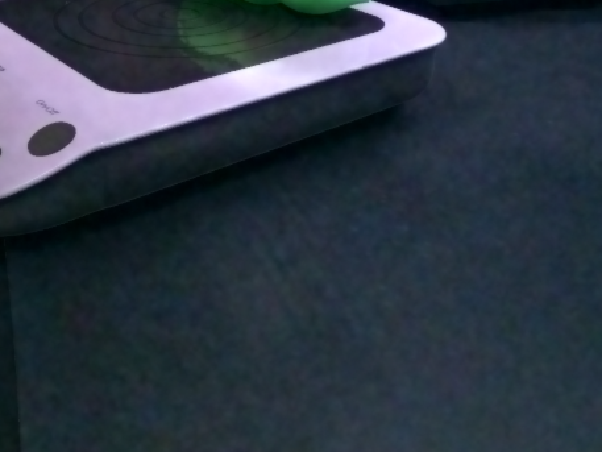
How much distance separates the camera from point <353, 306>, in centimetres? 18.9 cm
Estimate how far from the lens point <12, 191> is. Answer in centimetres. 17.7 cm
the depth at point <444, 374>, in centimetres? 17.1 cm
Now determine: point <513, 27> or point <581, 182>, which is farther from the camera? point <513, 27>
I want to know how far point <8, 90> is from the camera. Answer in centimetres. 21.0 cm
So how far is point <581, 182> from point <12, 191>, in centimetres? 17.2 cm
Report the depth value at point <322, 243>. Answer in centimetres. 21.1 cm
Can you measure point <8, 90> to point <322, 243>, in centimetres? 9.9 cm
